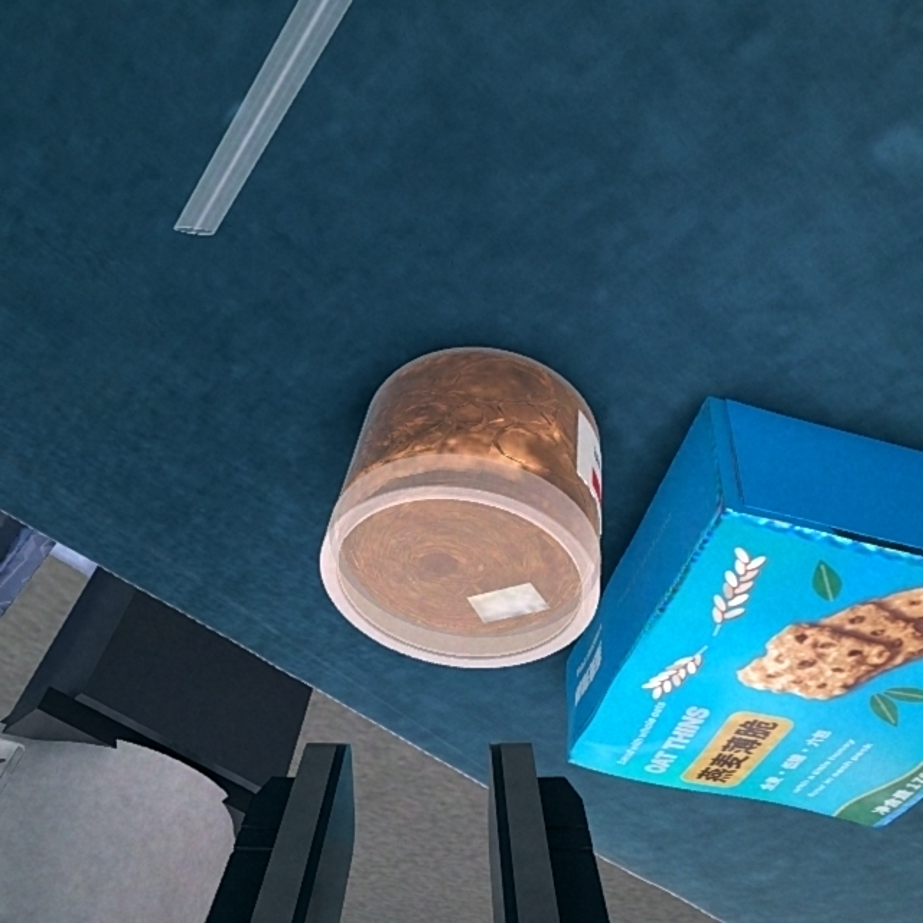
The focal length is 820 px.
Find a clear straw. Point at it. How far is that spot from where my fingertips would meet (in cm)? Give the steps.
Where the fingertips would meet: at (418, 817), depth ≈ 13.1 cm
Clear straw: at (310, 22), depth ≈ 19.6 cm
Ahead = object depth - fingertip depth = 19.6 - 13.1 = 6.5 cm
Right of the fingertips ≈ -2.9 cm
Down from the fingertips ≈ -16.1 cm
Total distance = √(ahead² + right² + down²) = √(6.5² + (-2.9)² + (-16.1)²) = 17.6 cm
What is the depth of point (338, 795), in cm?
12.3
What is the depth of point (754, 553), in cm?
24.2
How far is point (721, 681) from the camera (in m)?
0.285
